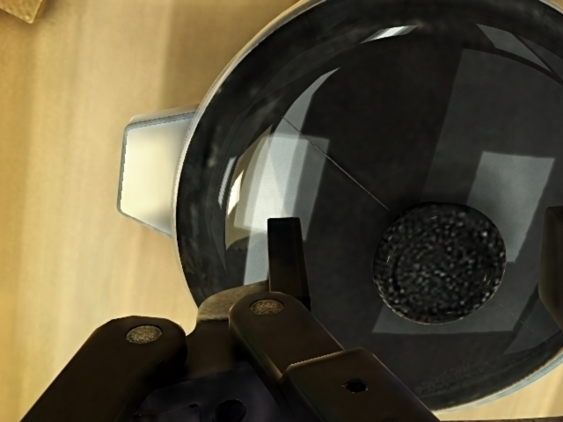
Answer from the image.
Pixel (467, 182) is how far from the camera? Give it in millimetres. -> Roughly 186 mm from the viewpoint.
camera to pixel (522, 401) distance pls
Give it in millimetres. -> It's 303 mm away.
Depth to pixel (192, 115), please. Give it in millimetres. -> The depth is 204 mm.
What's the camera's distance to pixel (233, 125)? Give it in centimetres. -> About 18.1 cm.
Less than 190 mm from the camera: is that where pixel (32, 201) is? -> no
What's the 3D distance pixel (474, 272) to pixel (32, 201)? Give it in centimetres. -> About 15.9 cm.
